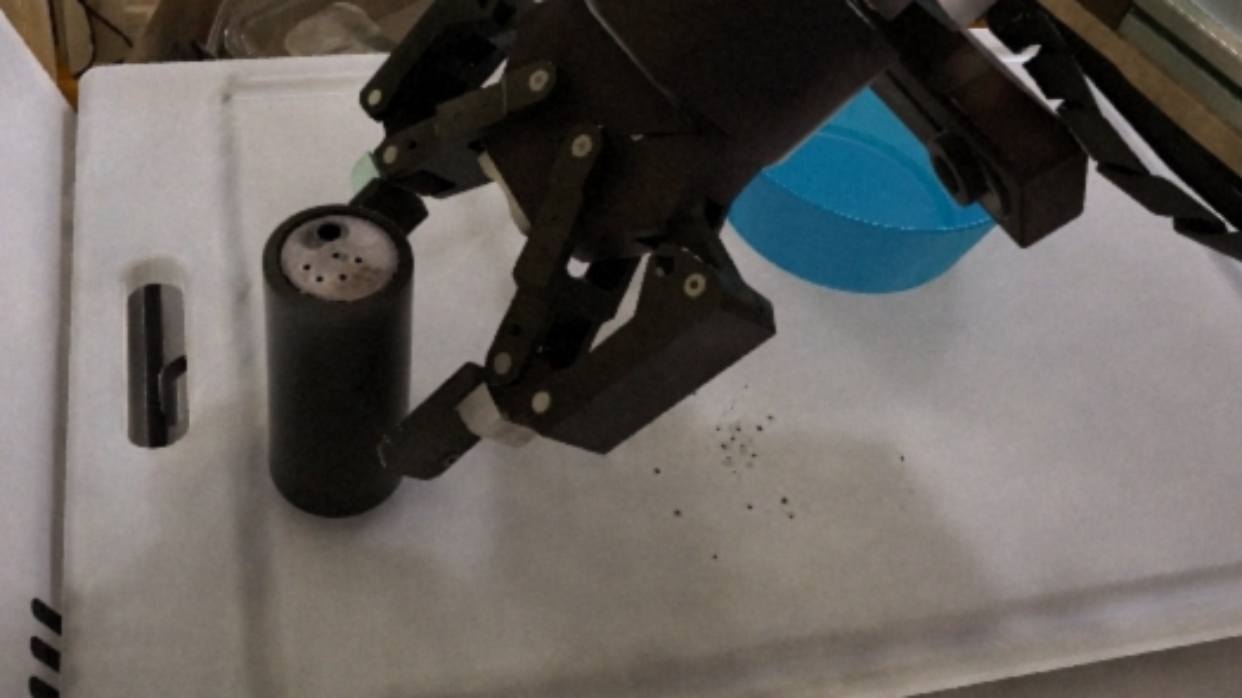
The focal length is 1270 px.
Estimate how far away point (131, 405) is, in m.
0.440
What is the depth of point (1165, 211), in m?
0.315
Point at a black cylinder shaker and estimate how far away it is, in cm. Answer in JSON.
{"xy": [330, 446], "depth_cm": 34.5}
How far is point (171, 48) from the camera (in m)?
0.745
